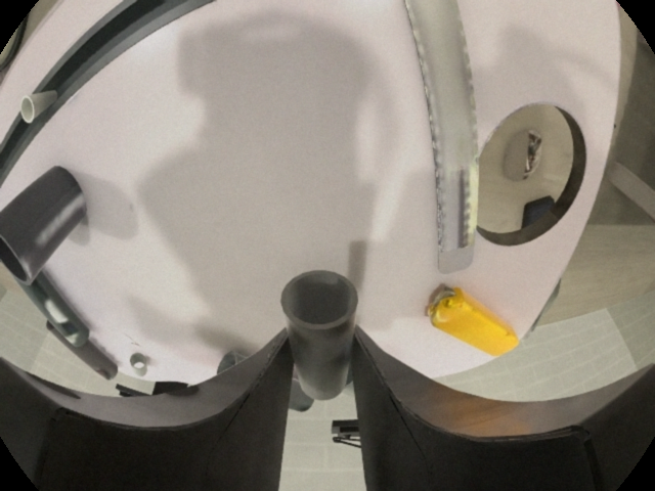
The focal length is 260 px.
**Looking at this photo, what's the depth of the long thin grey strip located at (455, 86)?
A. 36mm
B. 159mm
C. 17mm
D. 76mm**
D

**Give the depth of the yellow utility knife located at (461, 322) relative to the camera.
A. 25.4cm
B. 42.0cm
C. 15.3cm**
C

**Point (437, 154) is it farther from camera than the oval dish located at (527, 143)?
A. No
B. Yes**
A

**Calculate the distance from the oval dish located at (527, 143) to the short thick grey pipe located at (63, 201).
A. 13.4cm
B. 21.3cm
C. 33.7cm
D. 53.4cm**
D

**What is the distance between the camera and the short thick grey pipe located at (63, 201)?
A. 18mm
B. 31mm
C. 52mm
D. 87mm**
D

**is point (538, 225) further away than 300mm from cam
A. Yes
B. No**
B

